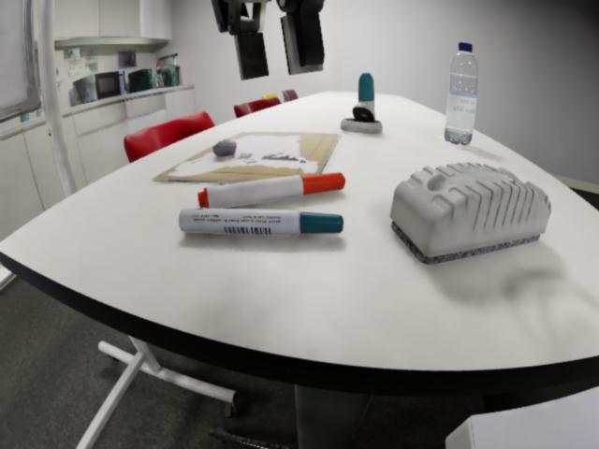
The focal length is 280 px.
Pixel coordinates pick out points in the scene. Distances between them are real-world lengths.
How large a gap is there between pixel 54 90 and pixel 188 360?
2.964ft

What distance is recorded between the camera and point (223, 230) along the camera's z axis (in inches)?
7.78

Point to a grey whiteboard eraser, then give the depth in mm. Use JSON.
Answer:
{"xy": [433, 204], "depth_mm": 160}

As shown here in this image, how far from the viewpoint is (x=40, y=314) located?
93.8 cm

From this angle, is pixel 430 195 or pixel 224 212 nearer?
pixel 430 195

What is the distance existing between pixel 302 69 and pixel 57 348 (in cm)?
137.2

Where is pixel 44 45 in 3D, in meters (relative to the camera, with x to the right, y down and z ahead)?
(-0.441, -0.310, 0.268)

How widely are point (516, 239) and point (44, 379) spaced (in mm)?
1403

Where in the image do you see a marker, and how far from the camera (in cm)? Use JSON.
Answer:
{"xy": [225, 220], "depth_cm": 19.4}

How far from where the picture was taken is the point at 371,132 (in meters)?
0.533

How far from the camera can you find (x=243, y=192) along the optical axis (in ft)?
0.777

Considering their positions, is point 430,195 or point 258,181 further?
point 258,181

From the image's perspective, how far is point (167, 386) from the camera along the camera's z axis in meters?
0.759

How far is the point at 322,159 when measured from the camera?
0.365 metres

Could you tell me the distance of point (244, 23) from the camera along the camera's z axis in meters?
0.170

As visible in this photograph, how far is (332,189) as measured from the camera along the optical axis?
10.47 inches

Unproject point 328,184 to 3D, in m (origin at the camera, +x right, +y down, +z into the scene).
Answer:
(0.027, -0.037, 0.259)

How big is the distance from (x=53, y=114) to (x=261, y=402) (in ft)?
2.972

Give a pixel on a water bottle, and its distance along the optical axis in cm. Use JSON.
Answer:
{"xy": [457, 97], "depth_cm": 45.2}

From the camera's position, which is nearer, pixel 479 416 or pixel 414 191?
pixel 479 416
